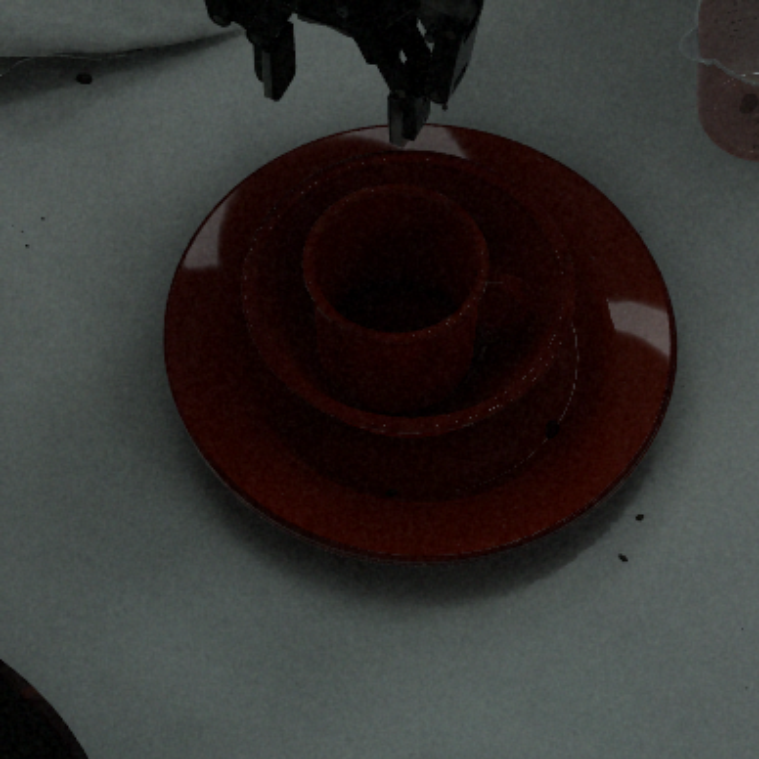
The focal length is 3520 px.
Q1. I'm about to grab the red mug at x=413, y=308. How wide is it?
(a) 0.11 m
(b) 0.05 m
A1. a

Q2. Quick one: depth of the red mug at x=413, y=308?
(a) 0.72 m
(b) 0.45 m
(c) 1.81 m
(d) 1.14 m
A2. c

